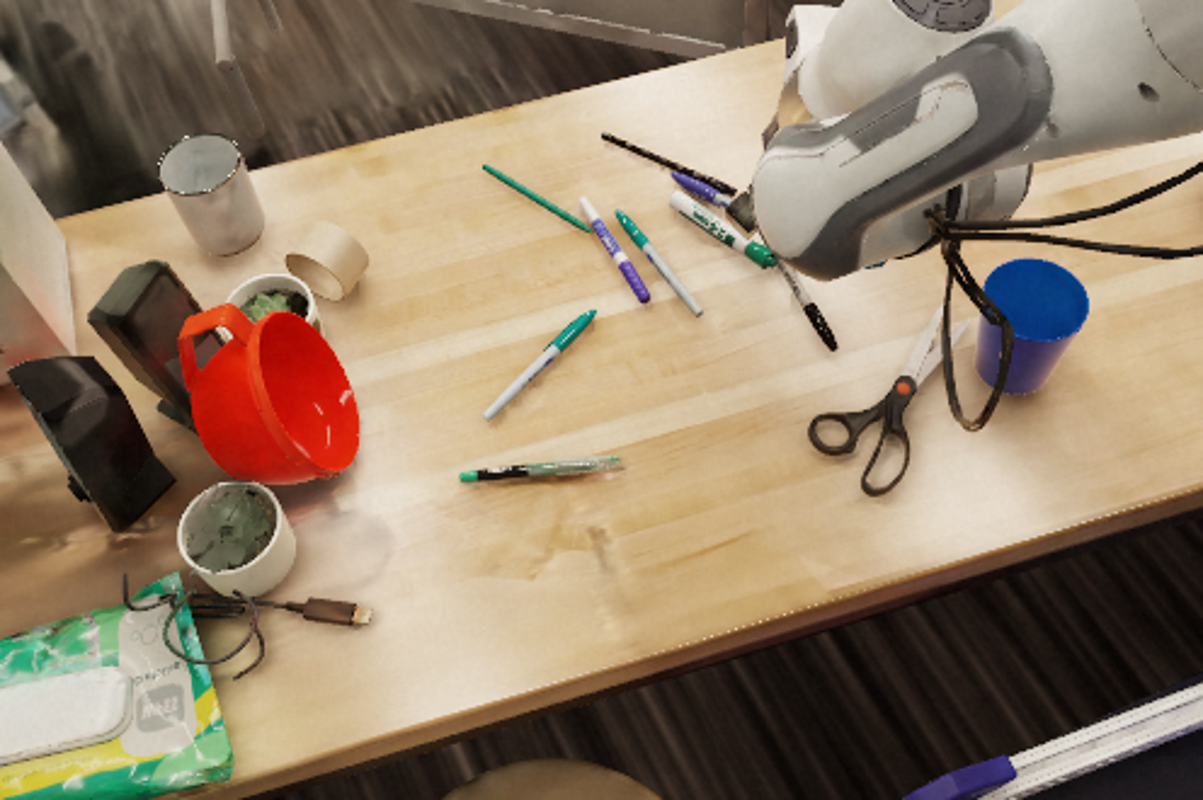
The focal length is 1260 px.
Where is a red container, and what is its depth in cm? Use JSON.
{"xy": [311, 425], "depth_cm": 107.7}
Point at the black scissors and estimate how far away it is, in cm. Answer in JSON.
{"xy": [915, 376], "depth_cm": 105.8}
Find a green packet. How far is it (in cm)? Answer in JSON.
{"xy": [115, 718], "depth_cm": 91.1}
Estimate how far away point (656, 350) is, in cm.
110.2
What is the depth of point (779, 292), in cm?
112.9
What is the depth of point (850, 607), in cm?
97.9
